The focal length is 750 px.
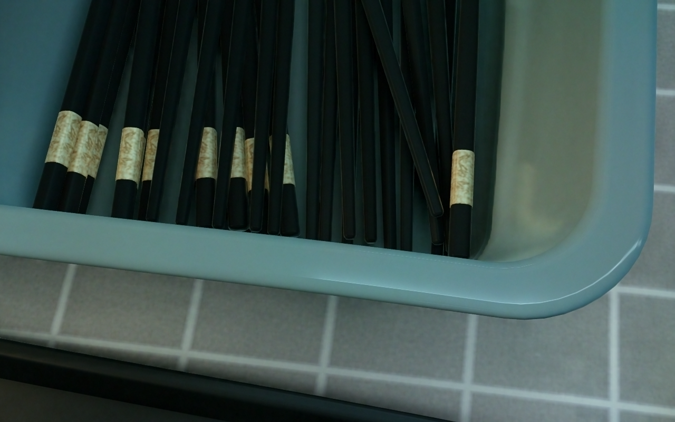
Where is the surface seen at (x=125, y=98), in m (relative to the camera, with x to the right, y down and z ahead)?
(-0.083, -0.044, 0.297)

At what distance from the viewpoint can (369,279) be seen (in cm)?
17.4

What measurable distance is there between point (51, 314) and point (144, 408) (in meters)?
0.052

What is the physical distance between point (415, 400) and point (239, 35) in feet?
0.494

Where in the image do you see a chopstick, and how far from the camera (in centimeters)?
(391, 199), 26.9 centimeters

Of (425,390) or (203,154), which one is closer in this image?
(425,390)

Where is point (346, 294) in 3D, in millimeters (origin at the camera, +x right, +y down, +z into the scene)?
(2, 19, 174)

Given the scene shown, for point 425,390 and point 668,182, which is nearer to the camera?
point 425,390

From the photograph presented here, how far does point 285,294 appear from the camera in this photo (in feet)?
0.883

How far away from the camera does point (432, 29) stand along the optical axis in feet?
0.939

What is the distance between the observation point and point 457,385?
254 mm

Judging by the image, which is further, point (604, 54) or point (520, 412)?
point (520, 412)

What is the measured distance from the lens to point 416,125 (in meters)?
0.268

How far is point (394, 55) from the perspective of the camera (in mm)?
278

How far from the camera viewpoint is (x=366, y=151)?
27.1 cm

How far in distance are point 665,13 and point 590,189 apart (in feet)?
0.509

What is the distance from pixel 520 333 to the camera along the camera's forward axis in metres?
0.258

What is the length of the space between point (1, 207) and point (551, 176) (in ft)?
0.473
